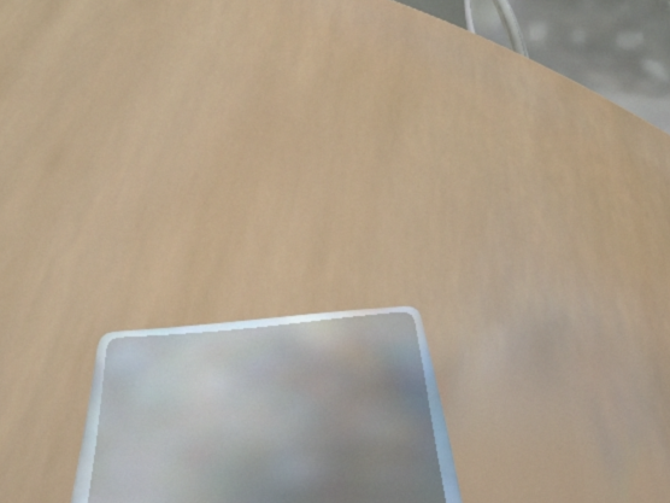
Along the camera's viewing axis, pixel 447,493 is 116 millimetres out.
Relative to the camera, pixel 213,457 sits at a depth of 123 millimetres.
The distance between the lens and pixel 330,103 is 419 millimetres.
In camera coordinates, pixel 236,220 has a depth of 345 millimetres.
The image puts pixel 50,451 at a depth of 253 millimetres.
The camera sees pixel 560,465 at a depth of 283 millimetres.
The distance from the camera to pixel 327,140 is 395 millimetres.
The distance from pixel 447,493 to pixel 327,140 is 291 millimetres.
